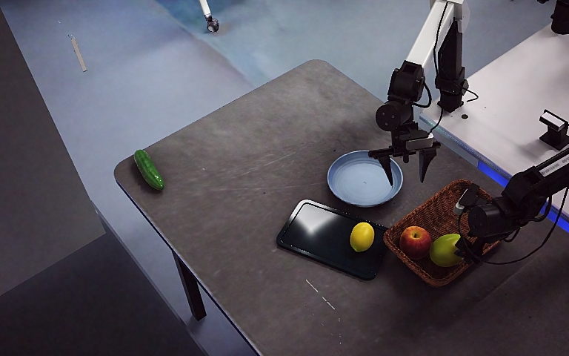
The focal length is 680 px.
Let me know the depth of the green vegetable at (139, 156). Answer: about 188 cm
Let me know the depth of the surface at (344, 215). Answer: about 173 cm
Let me know the depth of the yellow lemon at (365, 232). Answer: about 162 cm
Let me know the depth of the surface at (515, 275). Answer: about 158 cm
